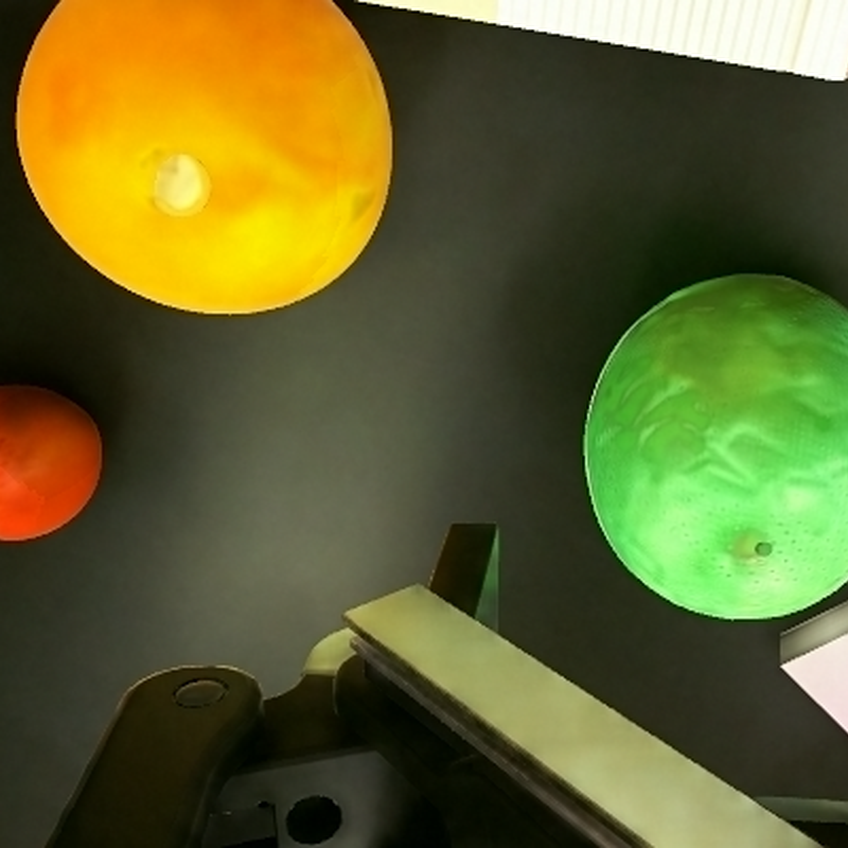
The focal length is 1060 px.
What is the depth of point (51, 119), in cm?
20.0
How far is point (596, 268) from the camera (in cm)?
26.9
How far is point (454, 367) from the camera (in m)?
0.291
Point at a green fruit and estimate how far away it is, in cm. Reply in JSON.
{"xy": [713, 501], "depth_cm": 22.3}
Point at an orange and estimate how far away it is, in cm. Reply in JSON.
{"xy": [227, 117], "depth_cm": 19.6}
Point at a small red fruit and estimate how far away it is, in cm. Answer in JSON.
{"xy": [22, 473], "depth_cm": 27.4}
